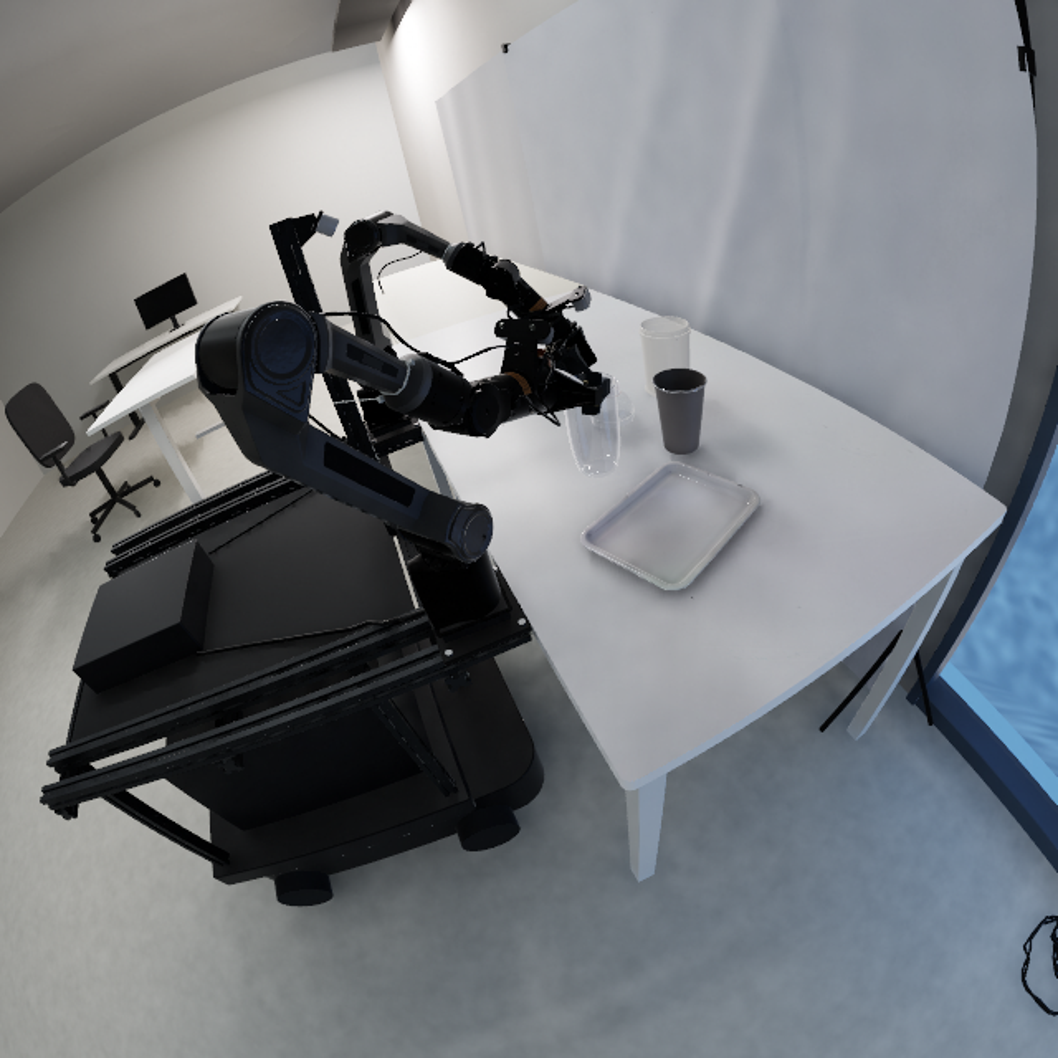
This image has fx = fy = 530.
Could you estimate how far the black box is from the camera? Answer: 70.9 centimetres
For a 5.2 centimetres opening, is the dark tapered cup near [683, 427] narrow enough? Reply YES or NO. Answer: NO
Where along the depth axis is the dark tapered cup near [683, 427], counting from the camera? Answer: 80.3 centimetres
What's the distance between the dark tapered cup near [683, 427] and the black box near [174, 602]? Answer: 87.0 centimetres
